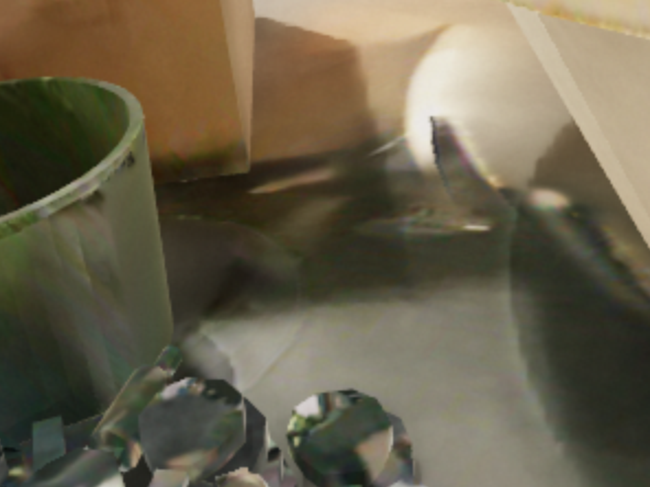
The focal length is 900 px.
Q: Which one is deeper in the image, point x=29, y=332 or point x=194, y=88? Reply in plain English.
A: Point x=194, y=88 sits farther back.
Q: What depth does the camera see point x=20, y=382 at in inches? Reply in plain English.
A: About 7.7 inches.
Q: Roughly how far is point x=58, y=202 from point x=194, y=88 in the actual scene in inches? Reply in plain English.
A: About 5.0 inches apart.
